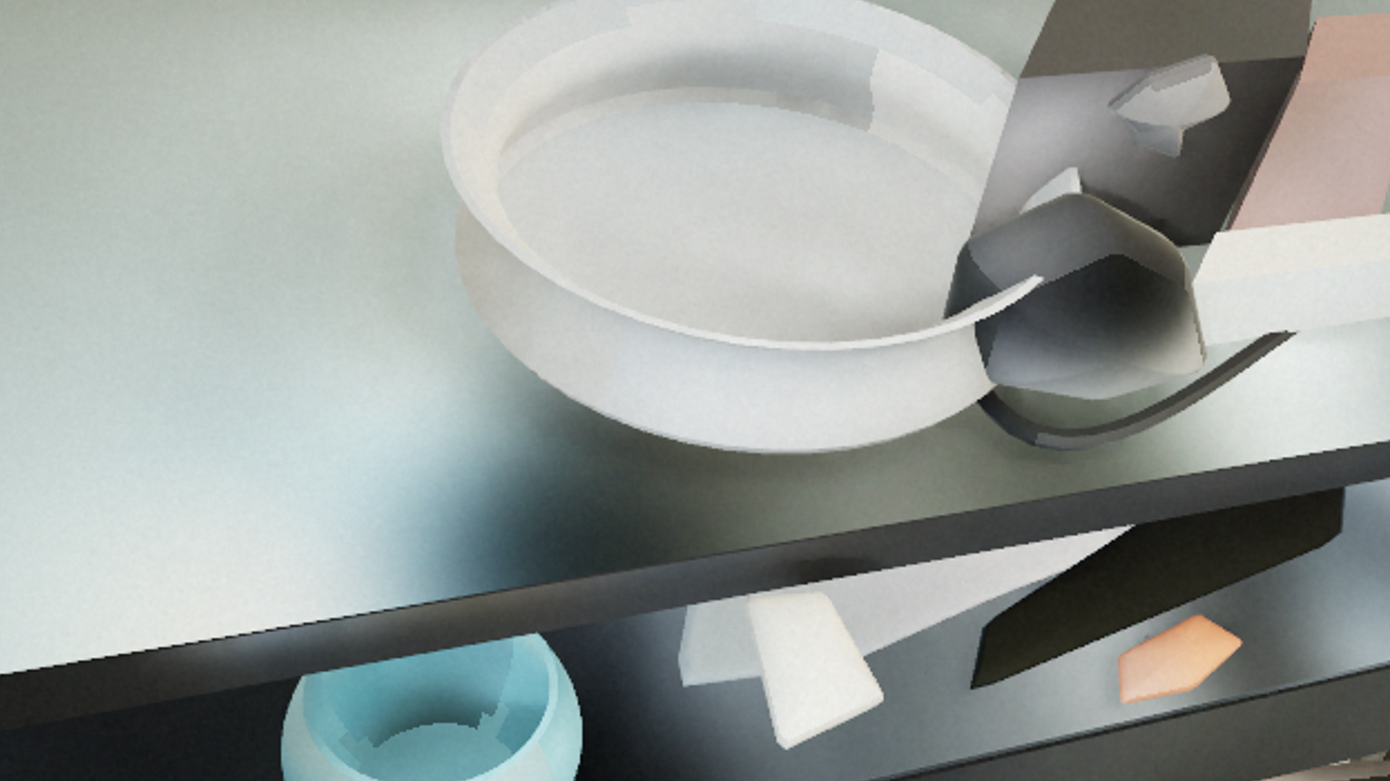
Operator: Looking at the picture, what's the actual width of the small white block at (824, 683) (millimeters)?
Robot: 28 mm.
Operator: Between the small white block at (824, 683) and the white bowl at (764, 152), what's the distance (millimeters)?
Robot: 265 mm.
